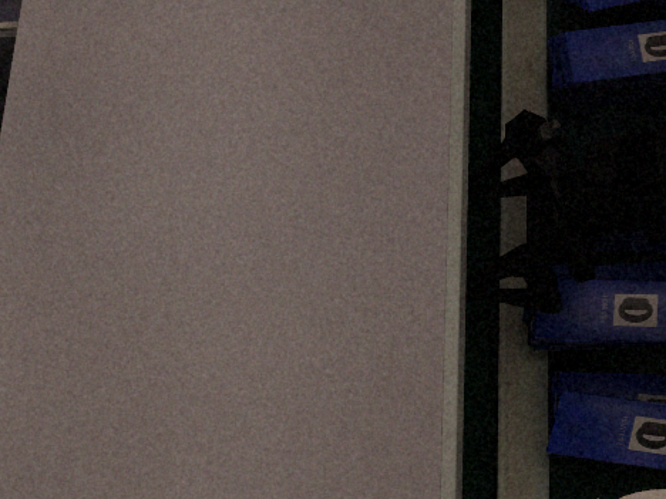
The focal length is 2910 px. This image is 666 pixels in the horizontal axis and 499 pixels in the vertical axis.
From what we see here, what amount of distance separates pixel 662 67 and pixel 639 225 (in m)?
0.29

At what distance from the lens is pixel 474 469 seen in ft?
7.42

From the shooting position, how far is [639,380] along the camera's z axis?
228.3cm

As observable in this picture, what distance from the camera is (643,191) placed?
2181 millimetres

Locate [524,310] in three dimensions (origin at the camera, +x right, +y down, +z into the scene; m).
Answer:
(0.154, 0.049, 2.338)

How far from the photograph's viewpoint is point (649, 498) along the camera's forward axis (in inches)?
80.08

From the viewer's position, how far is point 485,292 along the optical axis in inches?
88.05

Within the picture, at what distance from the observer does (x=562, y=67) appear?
247.0cm

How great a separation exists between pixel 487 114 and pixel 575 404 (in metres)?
0.34

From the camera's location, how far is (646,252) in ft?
7.82

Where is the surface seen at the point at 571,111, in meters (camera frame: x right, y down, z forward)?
(0.204, -0.118, 2.493)

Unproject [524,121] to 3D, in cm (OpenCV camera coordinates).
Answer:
(14.3, -9.5, 216.6)

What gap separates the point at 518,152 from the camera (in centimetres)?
217.6

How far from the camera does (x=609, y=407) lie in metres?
2.26
